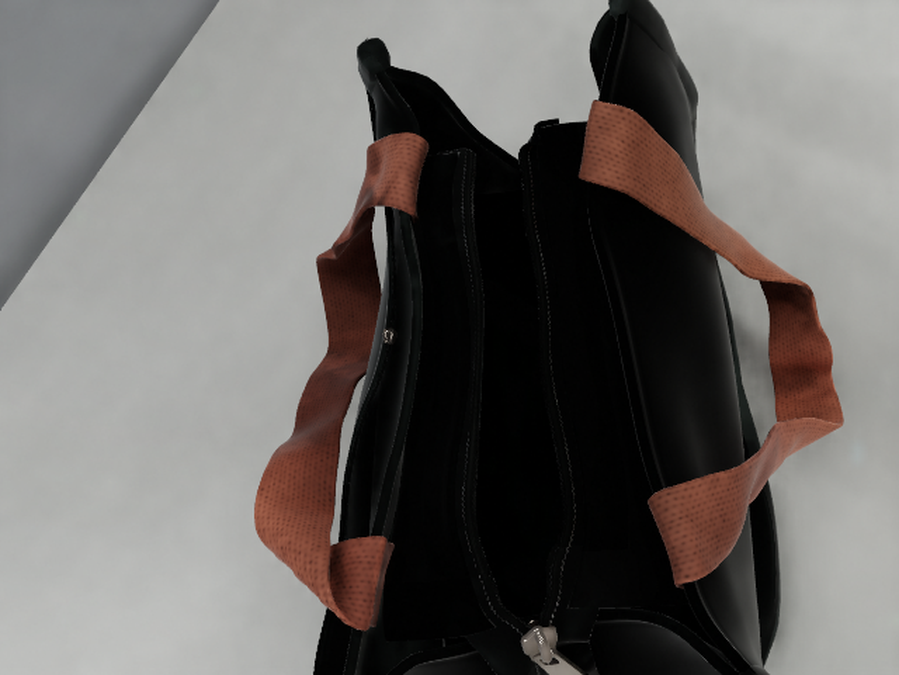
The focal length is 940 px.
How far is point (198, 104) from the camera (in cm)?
54.2
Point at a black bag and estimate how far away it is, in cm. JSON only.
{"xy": [627, 447], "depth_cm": 27.5}
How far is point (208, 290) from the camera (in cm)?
51.1
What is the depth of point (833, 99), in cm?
46.6
